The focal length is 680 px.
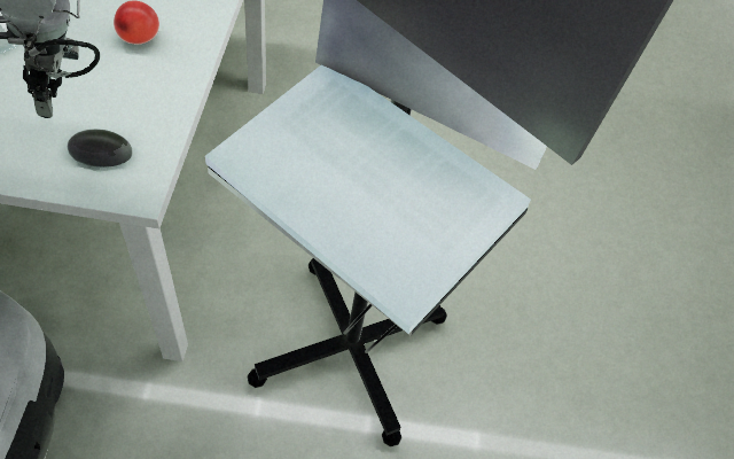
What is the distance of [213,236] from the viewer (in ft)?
6.211

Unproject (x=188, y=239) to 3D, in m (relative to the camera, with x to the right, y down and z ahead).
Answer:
(-0.496, 0.027, 1.880)

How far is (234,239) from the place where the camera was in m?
1.896

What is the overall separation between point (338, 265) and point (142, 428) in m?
1.006

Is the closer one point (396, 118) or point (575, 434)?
point (396, 118)

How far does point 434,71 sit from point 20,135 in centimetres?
66.7

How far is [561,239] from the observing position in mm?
2024

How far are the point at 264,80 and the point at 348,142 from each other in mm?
1408

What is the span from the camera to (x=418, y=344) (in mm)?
1772

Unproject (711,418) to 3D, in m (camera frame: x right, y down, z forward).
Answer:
(0.890, 0.487, 1.745)

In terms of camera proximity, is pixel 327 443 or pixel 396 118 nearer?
pixel 396 118

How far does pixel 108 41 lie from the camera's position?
121.1cm

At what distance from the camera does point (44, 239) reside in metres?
1.829

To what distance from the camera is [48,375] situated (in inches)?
54.57

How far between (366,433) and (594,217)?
99.4 cm

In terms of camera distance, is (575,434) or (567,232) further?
(567,232)

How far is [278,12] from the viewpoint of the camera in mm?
2481

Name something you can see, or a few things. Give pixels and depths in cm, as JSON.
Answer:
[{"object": "black oval dome", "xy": [112, 153], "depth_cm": 103.7}, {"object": "pale blue slab", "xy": [391, 235], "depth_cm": 81.8}, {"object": "red tomato", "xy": [127, 18], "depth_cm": 116.7}]
